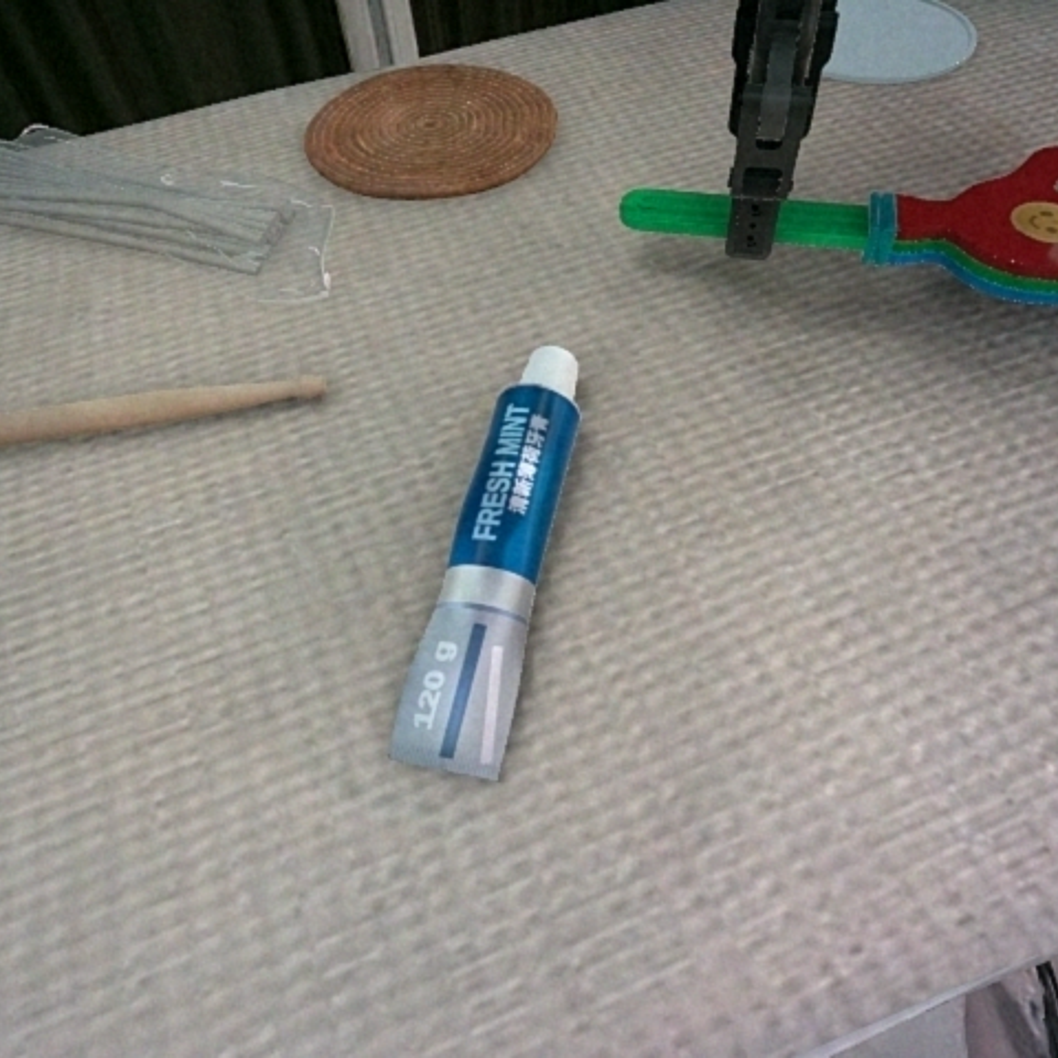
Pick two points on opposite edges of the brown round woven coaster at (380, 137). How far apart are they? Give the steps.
True size ≈ 16.4 cm
Edge pixels: (304, 132), (554, 132)
Apparent size = 554 - 304 = 250 px
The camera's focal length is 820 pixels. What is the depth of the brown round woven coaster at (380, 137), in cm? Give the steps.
Depth = focal length * true size / apparent size = 820 * 16.4 / 250 = 53.8 cm
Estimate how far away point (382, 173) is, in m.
0.499
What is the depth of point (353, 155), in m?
0.513
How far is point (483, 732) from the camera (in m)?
0.282
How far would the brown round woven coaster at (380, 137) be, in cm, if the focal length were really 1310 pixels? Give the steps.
Depth = focal length * true size / apparent size = 1310 * 16.4 / 250 = 85.9 cm
